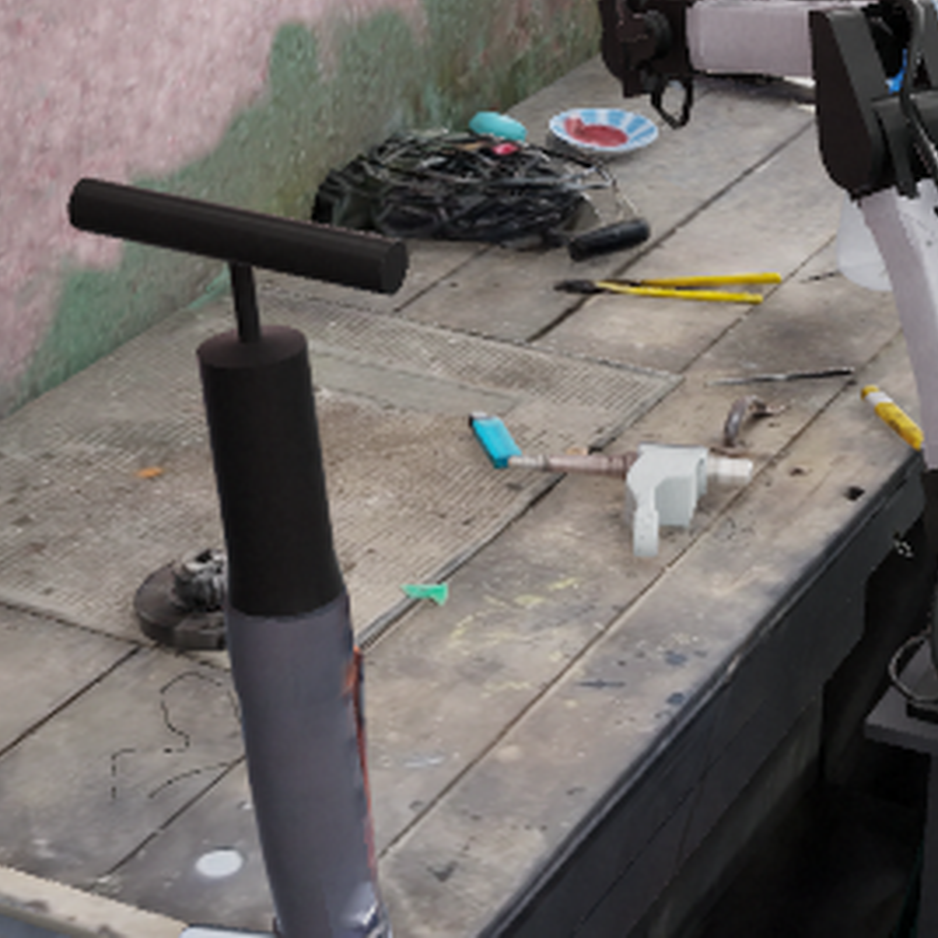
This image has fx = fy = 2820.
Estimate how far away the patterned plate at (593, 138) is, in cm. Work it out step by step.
Actual size ≈ 10.7 cm
Edges: (553, 131), (657, 131)
Size in pixels = 657 − 553 = 104 px
Depth = focal length × actual size / size in pixels = 2820 × 10.7 / 104 = 290.1 cm
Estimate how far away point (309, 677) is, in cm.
147.5
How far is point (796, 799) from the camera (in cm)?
286.6
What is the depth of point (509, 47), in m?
2.96
